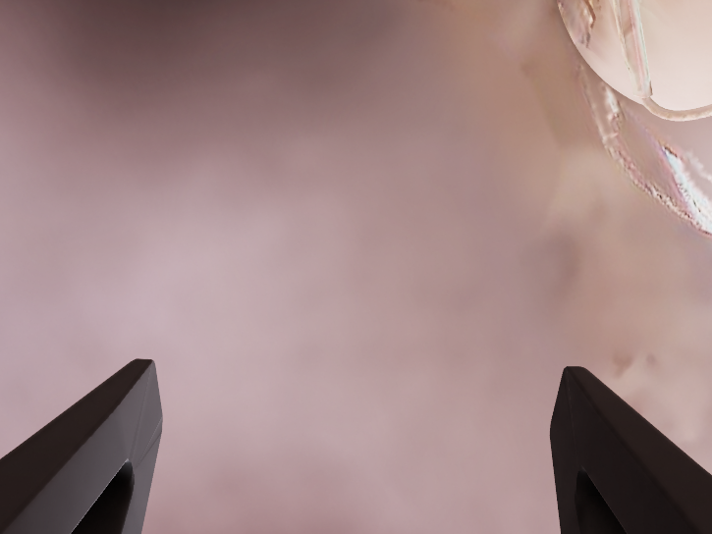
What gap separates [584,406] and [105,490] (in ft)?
0.22

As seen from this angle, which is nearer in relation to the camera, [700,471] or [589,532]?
[700,471]

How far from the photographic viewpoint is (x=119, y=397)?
0.10 meters

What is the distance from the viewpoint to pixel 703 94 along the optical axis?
0.48m

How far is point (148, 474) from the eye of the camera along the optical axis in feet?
0.38

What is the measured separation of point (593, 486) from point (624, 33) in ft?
1.42

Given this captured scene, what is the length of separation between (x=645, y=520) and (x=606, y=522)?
0.073 feet

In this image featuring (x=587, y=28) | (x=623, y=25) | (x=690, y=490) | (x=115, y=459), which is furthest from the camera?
(x=587, y=28)

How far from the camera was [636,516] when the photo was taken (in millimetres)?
84

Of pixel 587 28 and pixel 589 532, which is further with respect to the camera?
pixel 587 28

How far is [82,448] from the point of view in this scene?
0.09 metres

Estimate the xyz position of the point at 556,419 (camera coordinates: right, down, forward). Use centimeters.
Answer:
(3.0, 2.3, 11.5)

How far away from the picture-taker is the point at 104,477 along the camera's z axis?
0.315ft

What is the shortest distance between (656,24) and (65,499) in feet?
1.51

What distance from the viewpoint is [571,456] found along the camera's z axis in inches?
4.21

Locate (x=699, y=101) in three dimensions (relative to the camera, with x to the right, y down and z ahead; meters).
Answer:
(0.234, -0.112, 0.503)

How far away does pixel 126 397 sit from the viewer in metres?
0.10

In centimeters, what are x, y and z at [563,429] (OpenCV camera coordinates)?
(3.0, 2.4, 11.1)

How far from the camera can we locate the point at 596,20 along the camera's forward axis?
0.52 m

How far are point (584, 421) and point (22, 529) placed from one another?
0.221ft

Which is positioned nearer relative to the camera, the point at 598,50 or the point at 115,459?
the point at 115,459

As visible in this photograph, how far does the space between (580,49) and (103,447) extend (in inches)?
21.90

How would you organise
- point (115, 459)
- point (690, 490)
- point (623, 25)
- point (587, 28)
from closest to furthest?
point (690, 490), point (115, 459), point (623, 25), point (587, 28)
